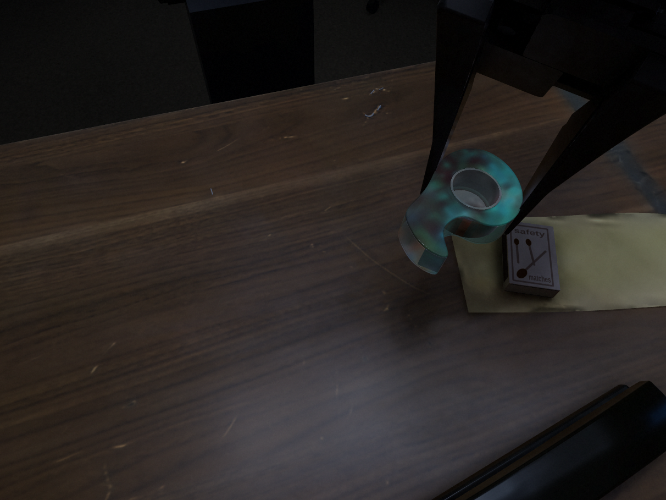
distance the black stapler located at (579,475) to point (493,412): 6.9 cm.
point (336,348) camera distance: 31.3 cm.
depth of the black stapler located at (579,475): 22.7 cm.
the green tape dispenser located at (469,208) depth (from camera): 25.3 cm.
camera proximity point (367,216) vs point (442,57): Point (442,57).
